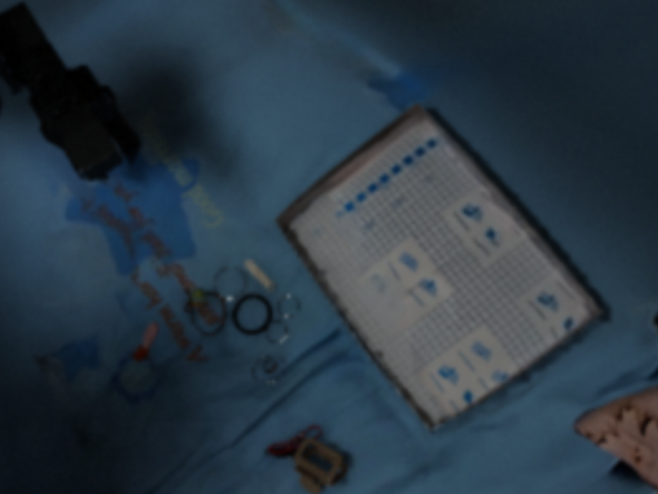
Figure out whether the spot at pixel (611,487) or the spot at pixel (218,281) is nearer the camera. spot at pixel (611,487)
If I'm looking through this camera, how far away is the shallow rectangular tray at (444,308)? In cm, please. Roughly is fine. 108
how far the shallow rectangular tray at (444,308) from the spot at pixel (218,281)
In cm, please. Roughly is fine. 31
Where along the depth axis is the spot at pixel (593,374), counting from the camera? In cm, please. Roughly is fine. 102
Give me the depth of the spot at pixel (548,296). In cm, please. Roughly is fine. 106
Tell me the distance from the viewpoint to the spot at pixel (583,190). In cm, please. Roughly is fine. 113
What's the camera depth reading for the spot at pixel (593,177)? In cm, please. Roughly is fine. 115
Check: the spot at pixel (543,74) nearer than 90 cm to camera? No
